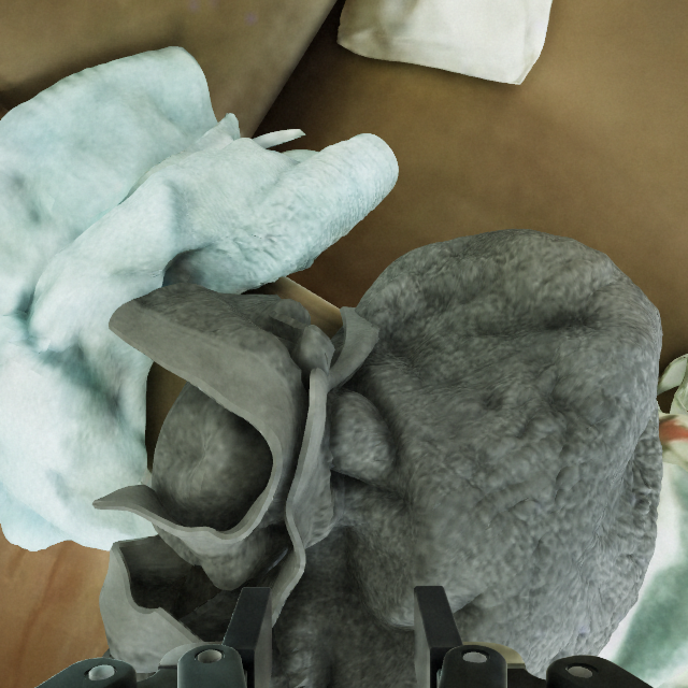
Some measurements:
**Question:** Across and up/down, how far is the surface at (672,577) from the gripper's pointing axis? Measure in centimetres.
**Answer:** right by 13.8 centimetres and down by 3.2 centimetres

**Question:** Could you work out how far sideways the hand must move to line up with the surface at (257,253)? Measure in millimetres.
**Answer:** left by 33 millimetres

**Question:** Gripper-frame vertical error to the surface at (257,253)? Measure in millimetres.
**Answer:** up by 101 millimetres

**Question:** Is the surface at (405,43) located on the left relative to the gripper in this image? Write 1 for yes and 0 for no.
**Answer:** 0

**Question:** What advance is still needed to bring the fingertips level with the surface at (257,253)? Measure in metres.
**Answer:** approximately 0.108 metres

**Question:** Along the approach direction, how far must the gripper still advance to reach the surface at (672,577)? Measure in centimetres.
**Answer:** approximately 12.6 centimetres

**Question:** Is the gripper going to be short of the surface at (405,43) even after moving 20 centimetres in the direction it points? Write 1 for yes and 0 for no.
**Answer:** 1

